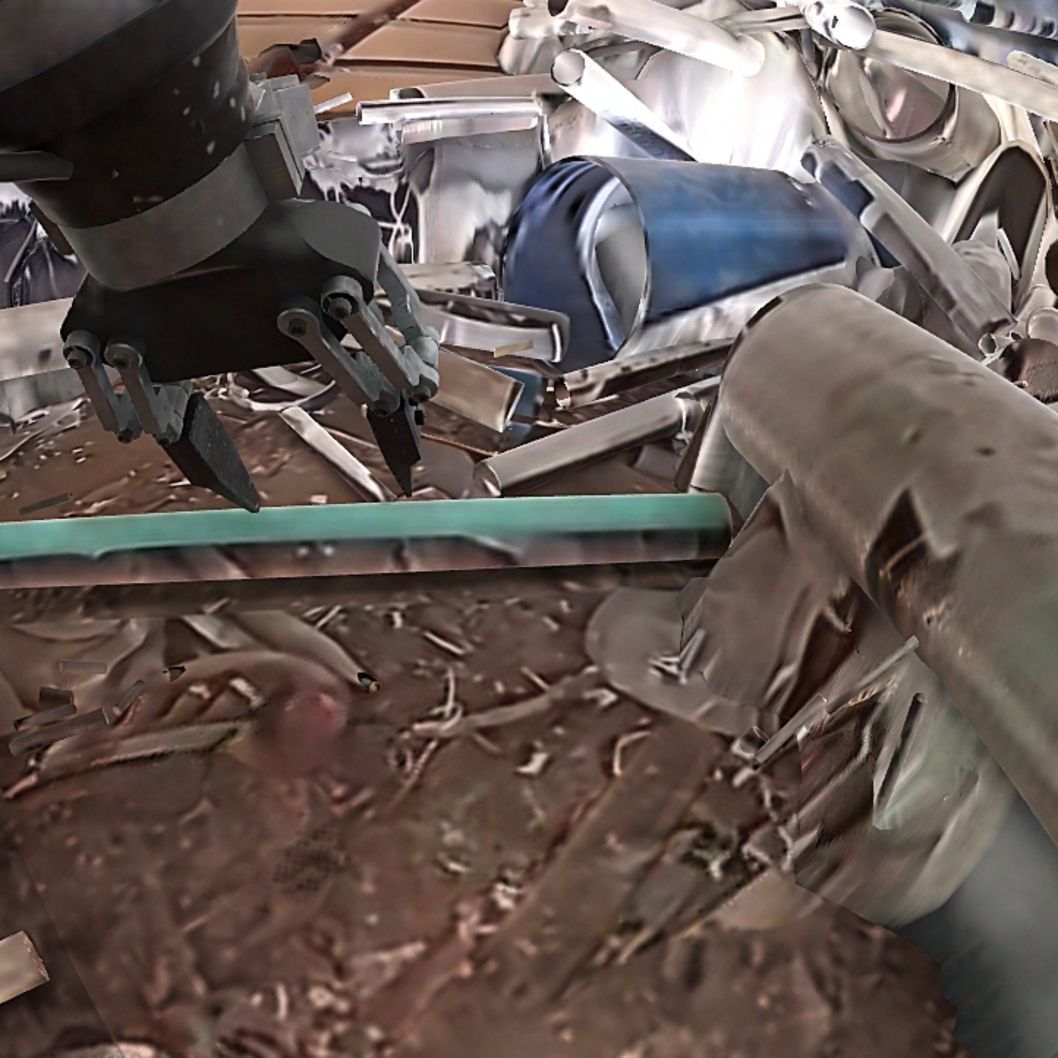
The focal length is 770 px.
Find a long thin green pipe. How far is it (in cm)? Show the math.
Position in the image: (572, 529)
Opposite edges: (208, 510), (211, 580)
Size in the image = sqrt((211 - 208)^2 + (580 - 510)^2) = 70 px
Actual size: about 3.1 cm
Depth = focal length * actual size / size in the image = 770 * 3.1 / 70 = 34.1 cm
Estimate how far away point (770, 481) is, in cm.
30.9
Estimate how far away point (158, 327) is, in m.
0.193
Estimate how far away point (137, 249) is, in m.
0.152
